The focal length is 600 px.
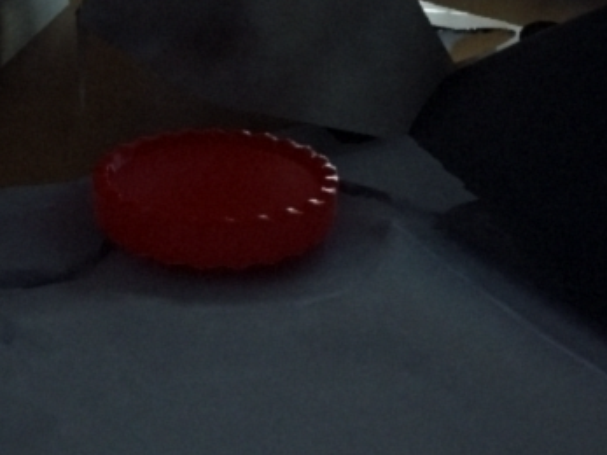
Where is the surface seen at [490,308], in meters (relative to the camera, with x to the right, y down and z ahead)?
(0.019, 0.008, 0.065)

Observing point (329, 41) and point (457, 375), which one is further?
point (329, 41)

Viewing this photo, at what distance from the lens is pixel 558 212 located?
8.2 centimetres

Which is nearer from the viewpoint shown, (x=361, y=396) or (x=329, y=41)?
(x=361, y=396)

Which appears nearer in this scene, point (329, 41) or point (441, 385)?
point (441, 385)

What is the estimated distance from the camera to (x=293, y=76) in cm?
9.7

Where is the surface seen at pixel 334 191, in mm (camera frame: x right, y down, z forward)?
(4, -5, 74)

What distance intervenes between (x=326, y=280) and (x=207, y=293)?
0.01 meters

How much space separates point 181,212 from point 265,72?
0.03m

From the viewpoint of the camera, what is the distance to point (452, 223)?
3.23 inches

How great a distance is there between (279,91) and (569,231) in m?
0.05

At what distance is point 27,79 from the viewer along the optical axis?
139 mm

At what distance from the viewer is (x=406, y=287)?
0.219 ft

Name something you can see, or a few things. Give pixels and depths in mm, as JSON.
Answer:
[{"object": "red disc", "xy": [179, 181], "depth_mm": 77}]

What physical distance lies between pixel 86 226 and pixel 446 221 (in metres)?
0.05

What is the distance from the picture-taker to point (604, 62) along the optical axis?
0.376 ft

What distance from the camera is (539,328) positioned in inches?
2.56

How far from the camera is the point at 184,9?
8.8cm
